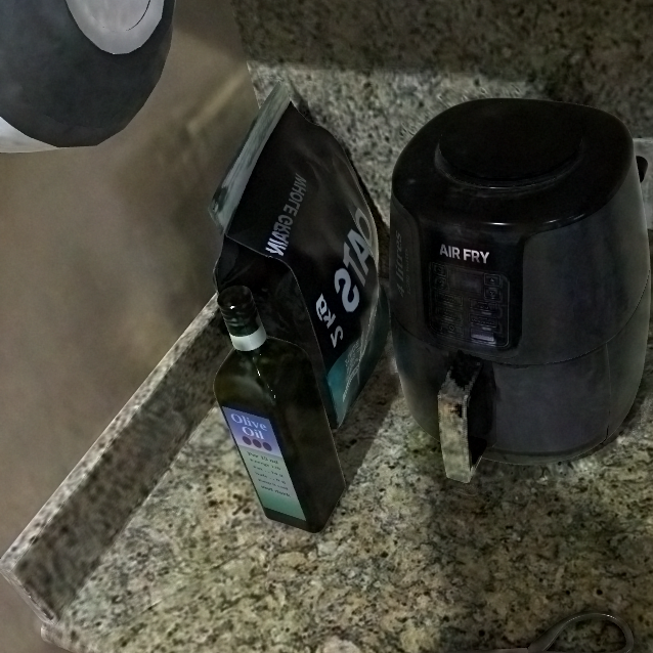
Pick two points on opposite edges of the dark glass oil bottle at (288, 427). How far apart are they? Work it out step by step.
Physical span ≈ 9.5 cm
Endpoints: (236, 446), (326, 414)
Apparent span = √((326 - 236)² + (446 - 414)²) = 96 px
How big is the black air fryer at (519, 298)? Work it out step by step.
Physical span ≈ 38.0 cm
Endpoints: (519, 98), (519, 464)
Apparent span = 464 - 98 = 366 px
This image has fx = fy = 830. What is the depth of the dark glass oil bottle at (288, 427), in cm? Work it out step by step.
Distance from the camera = focal length · physical span / apparent span = 830 · 9.5 / 96 = 82.1 cm
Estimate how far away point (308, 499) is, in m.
0.857
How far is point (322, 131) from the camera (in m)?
1.042
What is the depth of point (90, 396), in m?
0.884
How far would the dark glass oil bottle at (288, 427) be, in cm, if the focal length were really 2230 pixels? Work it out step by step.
Distance from the camera = focal length · physical span / apparent span = 2230 · 9.5 / 96 = 220.7 cm
